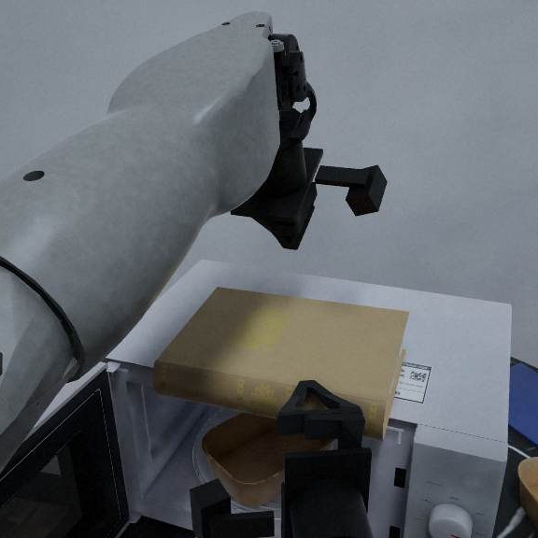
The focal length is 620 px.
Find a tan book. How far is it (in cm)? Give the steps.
Location: (332, 346)
Edge pixels: (179, 331), (399, 377)
Size in pixels = √((399 − 179)² + (377 − 331)²) = 225 px
Real size ≈ 22.9 cm
Distance = focal length × real size / size in pixels = 620 × 22.9 / 225 = 63.1 cm
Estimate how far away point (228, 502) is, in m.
0.467
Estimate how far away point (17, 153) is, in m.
1.328
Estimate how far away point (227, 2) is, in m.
1.112
